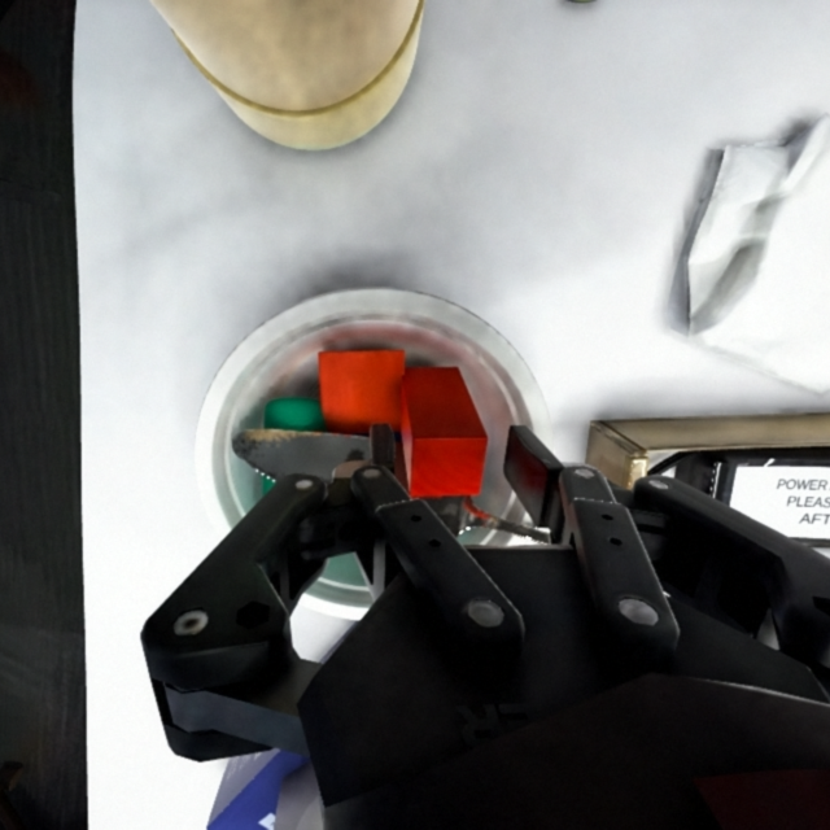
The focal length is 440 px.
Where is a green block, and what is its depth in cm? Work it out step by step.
Pixel: (297, 414)
Edges: (264, 411), (322, 415)
Apparent span = √((322 − 264)² + (415 − 411)²) = 58 px
Real span ≈ 2.7 cm
Distance = focal length × real span / apparent span = 440 × 2.7 / 58 = 20.5 cm
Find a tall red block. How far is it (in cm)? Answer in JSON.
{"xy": [448, 466], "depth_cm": 16.8}
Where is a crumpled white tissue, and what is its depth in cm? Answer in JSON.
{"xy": [786, 275], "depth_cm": 20.6}
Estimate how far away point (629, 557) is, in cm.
8.3
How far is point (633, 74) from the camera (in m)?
0.20
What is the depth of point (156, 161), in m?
0.21
